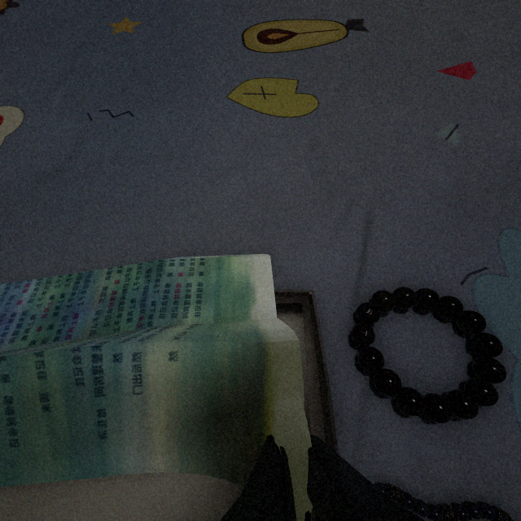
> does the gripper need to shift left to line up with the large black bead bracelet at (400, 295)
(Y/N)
N
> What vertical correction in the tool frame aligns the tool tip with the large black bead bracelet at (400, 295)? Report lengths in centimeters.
up 3.5 cm
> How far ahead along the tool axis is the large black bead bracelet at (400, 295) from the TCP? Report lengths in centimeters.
9.4 cm
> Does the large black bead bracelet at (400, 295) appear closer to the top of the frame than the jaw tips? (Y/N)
Y
